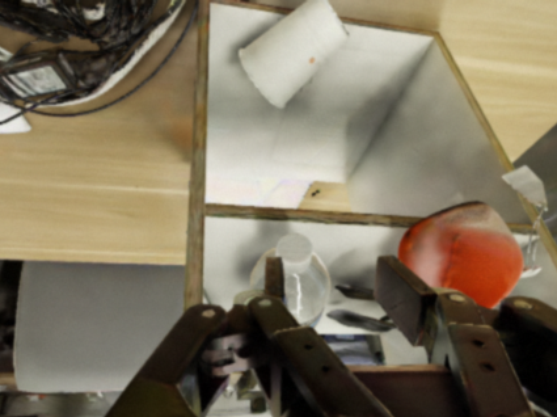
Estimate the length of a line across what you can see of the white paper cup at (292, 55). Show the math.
Actual span: about 11.2 cm
Opposite edges: (254, 83), (340, 21)
Span in pixels = sqrt((340 - 254)^2 + (83 - 21)^2) = 106 px
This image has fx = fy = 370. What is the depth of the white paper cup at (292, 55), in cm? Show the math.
Distance from the camera = focal length * actual span / span in pixels = 370 * 11.2 / 106 = 39.1 cm
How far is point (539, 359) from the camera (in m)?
0.118
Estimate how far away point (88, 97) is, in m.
0.530
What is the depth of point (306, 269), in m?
0.257
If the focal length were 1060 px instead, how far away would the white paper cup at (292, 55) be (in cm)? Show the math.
Distance from the camera = focal length * actual span / span in pixels = 1060 * 11.2 / 106 = 112.0 cm
